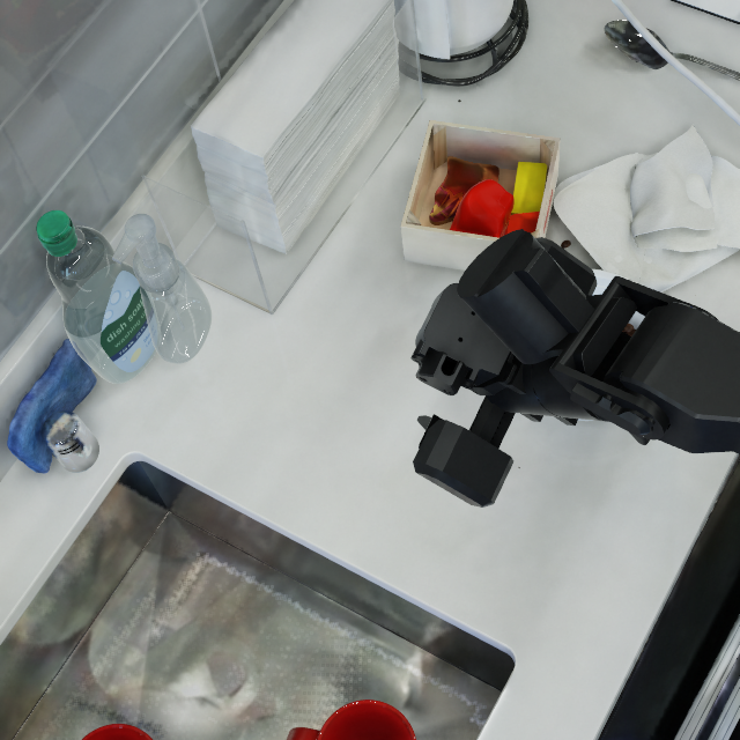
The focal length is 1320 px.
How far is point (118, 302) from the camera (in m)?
1.181
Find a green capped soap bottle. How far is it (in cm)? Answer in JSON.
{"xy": [87, 296], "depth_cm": 114.4}
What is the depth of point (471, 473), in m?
0.891
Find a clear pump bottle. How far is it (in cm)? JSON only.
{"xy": [180, 308], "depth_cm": 121.4}
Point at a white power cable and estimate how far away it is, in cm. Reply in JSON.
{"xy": [639, 26], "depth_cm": 130.2}
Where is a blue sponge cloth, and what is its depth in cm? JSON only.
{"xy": [47, 394], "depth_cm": 120.3}
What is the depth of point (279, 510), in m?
1.198
